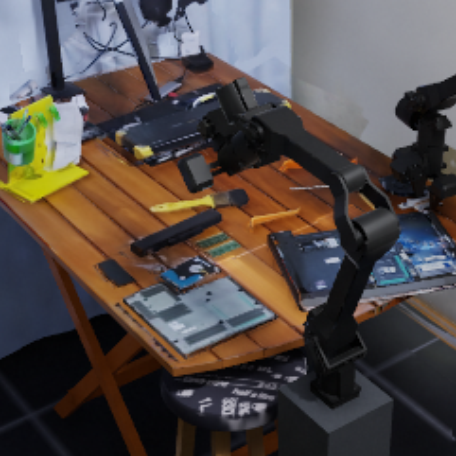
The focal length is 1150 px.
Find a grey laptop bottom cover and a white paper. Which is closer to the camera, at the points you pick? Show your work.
Grey laptop bottom cover: pixel (192, 332), depth ≈ 210.8 cm
White paper: pixel (72, 144), depth ≈ 262.4 cm
Compare the depths: 210.8 < 262.4
Closer: grey laptop bottom cover
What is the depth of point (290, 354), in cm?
217.4
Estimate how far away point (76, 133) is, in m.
2.615
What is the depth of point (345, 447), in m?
1.942
